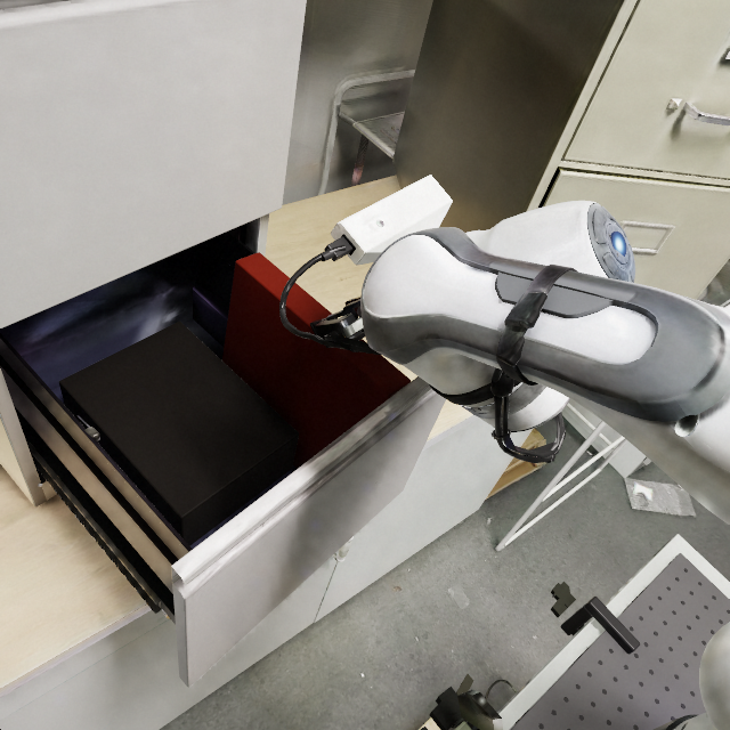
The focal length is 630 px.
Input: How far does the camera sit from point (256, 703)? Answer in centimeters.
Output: 153.2 cm
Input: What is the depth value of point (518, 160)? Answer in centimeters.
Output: 91.9 cm
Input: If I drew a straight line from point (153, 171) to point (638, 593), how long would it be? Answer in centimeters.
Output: 86.5 cm
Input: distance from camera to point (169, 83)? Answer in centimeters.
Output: 56.2 cm
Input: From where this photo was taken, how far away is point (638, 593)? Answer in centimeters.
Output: 93.0 cm
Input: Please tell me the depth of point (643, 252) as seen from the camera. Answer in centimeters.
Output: 96.8 cm
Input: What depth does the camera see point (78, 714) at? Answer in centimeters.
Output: 98.2 cm
